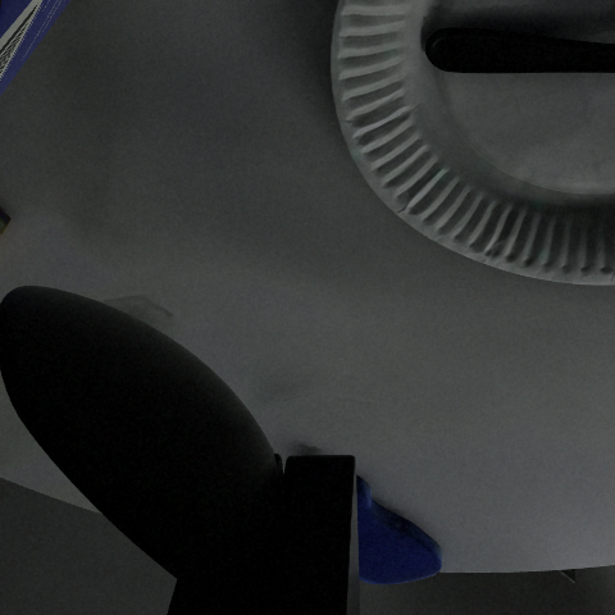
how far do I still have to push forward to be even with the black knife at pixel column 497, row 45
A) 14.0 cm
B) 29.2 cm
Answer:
B) 29.2 cm
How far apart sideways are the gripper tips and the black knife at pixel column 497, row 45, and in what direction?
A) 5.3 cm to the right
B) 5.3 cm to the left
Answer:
A) 5.3 cm to the right
